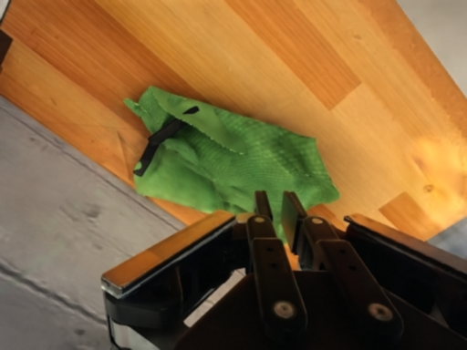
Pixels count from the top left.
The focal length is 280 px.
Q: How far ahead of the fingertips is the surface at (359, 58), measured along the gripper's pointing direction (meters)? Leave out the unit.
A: 0.061
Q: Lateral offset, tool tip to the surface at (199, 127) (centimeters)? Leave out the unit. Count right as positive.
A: -4.9
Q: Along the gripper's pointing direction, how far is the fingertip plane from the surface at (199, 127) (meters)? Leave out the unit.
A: 0.040
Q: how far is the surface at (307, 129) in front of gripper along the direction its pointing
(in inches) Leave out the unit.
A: 2.8
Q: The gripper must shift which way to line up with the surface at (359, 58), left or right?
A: right
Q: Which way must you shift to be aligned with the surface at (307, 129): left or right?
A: right
